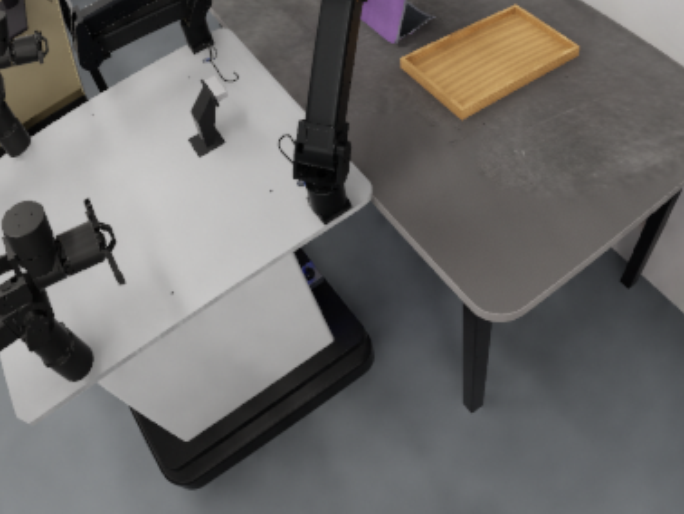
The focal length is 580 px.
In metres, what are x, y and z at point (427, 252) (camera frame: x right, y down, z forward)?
(0.133, -0.007, 0.886)

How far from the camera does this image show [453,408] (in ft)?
4.898

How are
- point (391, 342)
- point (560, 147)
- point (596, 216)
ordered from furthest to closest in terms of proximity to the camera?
1. point (391, 342)
2. point (560, 147)
3. point (596, 216)

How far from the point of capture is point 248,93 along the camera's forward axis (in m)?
1.152

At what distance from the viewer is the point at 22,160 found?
1.181 metres

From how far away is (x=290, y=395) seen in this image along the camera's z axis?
4.887ft

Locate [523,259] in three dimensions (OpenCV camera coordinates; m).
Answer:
(0.276, 0.006, 0.849)

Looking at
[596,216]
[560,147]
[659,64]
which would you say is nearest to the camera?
[596,216]

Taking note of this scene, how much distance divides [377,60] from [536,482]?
3.581 feet

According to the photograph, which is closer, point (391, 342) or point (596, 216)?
point (596, 216)

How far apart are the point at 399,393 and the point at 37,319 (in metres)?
1.041

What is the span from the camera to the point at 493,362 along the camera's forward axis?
153.8 cm

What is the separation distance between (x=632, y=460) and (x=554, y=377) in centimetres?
31.8

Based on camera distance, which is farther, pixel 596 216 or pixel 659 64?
pixel 659 64

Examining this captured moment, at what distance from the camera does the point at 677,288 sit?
145.4 cm

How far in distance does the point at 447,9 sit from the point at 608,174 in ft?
1.896

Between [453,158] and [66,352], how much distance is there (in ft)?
2.338

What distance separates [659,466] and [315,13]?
1.442 metres

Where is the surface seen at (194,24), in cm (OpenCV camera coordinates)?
(-34.7, -50.1, 119.2)

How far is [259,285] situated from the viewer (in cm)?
116.5

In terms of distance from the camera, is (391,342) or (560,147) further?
(391,342)

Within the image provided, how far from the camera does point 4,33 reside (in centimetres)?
97.9

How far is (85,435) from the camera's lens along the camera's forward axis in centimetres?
162.5
